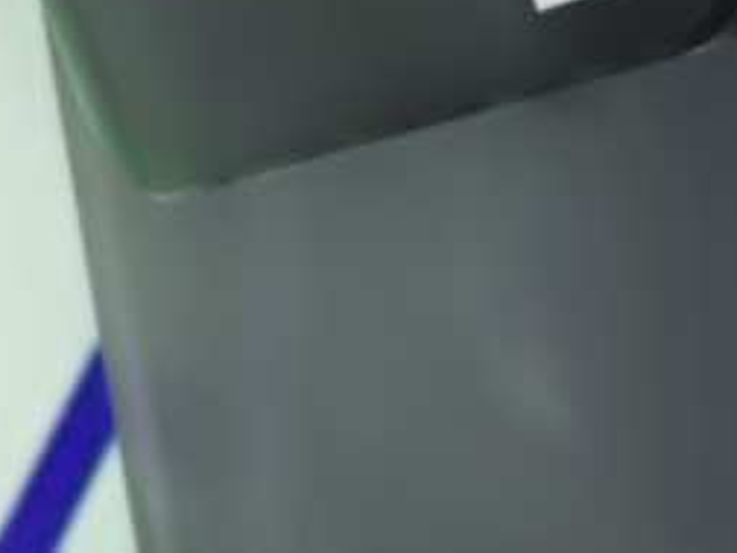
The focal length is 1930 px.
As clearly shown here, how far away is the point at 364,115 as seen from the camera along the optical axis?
0.542 ft

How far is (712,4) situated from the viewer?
126mm

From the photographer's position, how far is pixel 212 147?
0.624ft

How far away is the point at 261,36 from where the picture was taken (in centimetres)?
17.4

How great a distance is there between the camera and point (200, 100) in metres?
0.189

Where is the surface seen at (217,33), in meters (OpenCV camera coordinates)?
(-0.014, -0.023, 0.181)

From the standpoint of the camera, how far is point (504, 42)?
0.145 m

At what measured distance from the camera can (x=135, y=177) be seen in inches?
8.14

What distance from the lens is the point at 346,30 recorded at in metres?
0.163

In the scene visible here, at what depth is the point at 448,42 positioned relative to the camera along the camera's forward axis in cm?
15.1
